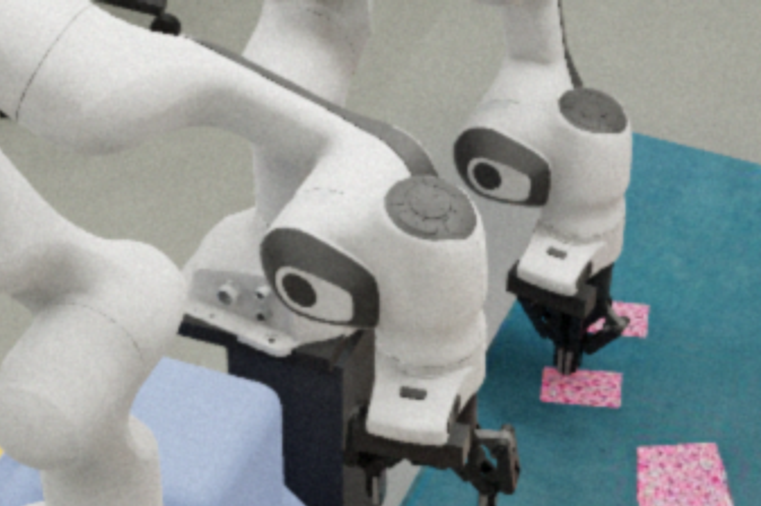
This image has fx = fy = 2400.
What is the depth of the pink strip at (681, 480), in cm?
256.2
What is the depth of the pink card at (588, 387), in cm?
261.5
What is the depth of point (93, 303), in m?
2.10
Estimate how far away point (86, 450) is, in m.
2.07
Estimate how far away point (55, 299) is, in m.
2.11
